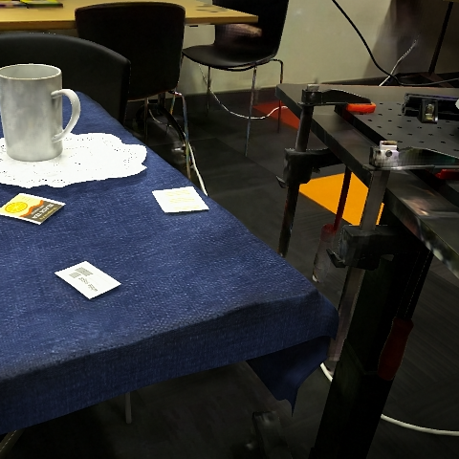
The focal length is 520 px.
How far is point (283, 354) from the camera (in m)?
0.605
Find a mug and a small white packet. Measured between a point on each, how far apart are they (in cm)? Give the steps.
Mug: at (36, 91), depth ≈ 71.3 cm
Small white packet: at (82, 276), depth ≈ 51.3 cm
Difference in the image plane ≈ 25.2 cm
Depth difference = 71.3 - 51.3 = 20.0 cm
Straight-line distance = √(difference in the image plane² + depth difference²) = √(25.2² + 20.0²) = 32.2 cm
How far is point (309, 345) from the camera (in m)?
0.600
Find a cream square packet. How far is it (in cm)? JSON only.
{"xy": [185, 197], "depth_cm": 68.0}
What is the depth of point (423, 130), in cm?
61.9
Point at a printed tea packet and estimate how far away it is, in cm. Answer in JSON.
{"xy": [37, 205], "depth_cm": 64.1}
